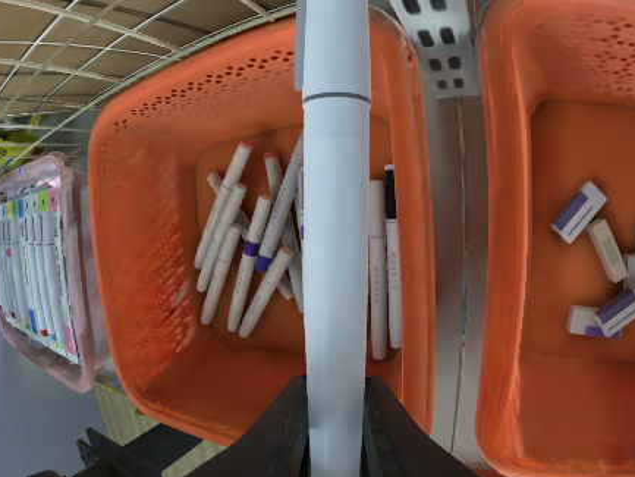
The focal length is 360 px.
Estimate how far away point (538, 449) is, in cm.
15.9
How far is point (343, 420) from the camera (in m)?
0.076
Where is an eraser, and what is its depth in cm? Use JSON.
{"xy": [590, 200], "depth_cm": 18.5}
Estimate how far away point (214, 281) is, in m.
0.301
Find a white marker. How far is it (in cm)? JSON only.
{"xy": [327, 256], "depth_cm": 6.8}
